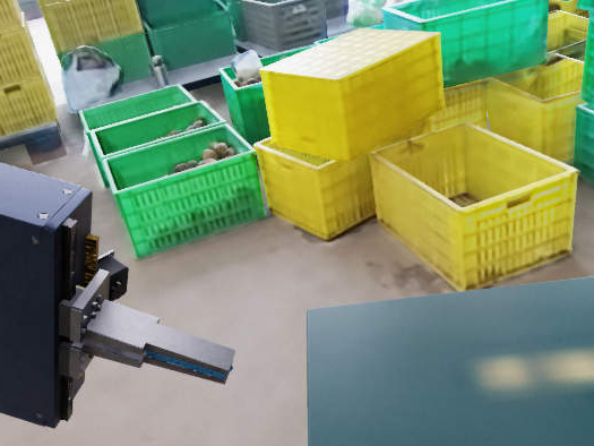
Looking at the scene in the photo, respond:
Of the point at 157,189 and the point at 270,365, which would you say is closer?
the point at 270,365

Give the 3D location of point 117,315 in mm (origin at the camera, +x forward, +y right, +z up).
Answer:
(352, -106, -54)

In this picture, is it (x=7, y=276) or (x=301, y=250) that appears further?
(x=301, y=250)

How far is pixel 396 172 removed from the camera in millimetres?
1717

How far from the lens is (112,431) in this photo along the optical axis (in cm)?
135.0

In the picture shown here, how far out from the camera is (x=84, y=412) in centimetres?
141.6

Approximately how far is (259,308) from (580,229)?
95.8 cm

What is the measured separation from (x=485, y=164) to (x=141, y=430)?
1.262 m

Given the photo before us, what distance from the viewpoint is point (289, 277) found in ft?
5.840

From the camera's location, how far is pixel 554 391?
28.0 centimetres

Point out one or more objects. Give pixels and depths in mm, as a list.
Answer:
- green crates (144, 196): 1930 mm
- yellow plastic crates (479, 220): 1500 mm

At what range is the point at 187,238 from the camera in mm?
2056

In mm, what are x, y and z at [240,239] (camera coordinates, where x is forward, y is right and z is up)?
(2026, -190, -55)

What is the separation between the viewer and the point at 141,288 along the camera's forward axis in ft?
6.093

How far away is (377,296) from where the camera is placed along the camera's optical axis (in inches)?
64.57

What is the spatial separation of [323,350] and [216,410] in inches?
43.56

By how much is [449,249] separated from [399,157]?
16.72 inches

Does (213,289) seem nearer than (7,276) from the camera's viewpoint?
No
